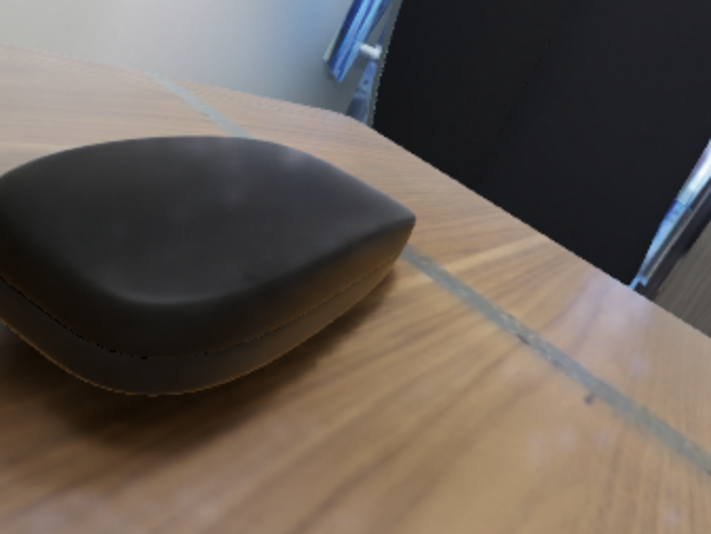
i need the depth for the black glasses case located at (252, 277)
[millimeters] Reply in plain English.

From the lens, the black glasses case located at (252, 277) is about 111 mm away.

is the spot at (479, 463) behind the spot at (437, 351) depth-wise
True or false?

false

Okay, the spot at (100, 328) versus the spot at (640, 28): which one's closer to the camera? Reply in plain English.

In this photo, of the spot at (100, 328) and the spot at (640, 28), the one closer to the camera is the spot at (100, 328).

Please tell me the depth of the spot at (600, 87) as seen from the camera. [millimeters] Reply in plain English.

The spot at (600, 87) lies at roughly 1403 mm from the camera.

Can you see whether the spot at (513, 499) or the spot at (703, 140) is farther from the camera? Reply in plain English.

When the spot at (513, 499) and the spot at (703, 140) are compared by camera distance, the farther is the spot at (703, 140).

